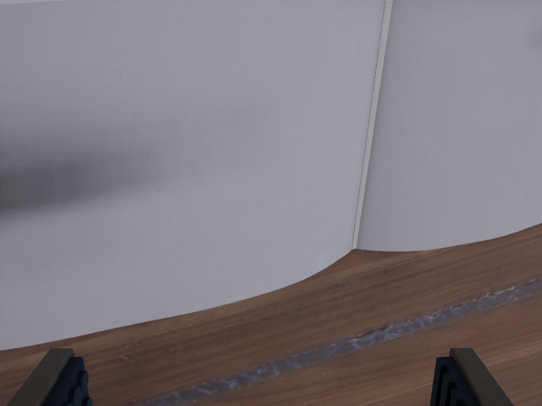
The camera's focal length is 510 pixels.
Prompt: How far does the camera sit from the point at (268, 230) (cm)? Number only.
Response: 28.2

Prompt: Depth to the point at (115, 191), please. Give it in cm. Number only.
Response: 23.9

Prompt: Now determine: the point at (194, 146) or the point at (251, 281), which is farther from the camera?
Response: point at (251, 281)

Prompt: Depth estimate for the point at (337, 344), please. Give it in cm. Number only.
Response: 40.0

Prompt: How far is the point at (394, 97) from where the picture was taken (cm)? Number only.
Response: 27.9

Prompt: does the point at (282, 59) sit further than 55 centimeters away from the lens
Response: No

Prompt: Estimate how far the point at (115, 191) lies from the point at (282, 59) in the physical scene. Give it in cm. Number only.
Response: 9.9

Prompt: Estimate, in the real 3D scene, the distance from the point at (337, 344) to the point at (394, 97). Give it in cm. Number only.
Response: 20.9

